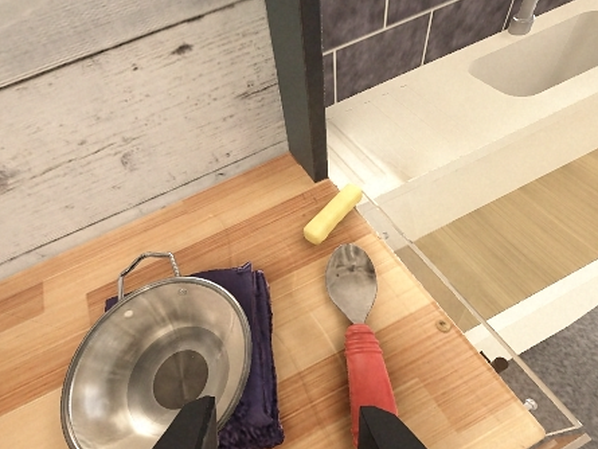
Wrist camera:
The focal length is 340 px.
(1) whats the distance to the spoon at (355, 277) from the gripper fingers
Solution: About 11.4 cm.
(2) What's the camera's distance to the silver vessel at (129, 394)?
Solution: About 18.9 cm.
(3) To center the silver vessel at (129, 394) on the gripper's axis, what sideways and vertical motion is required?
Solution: Left: 8.7 cm, then down: 2.5 cm.
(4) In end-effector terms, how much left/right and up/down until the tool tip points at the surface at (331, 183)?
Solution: Right: 3.7 cm, then up: 9.1 cm.
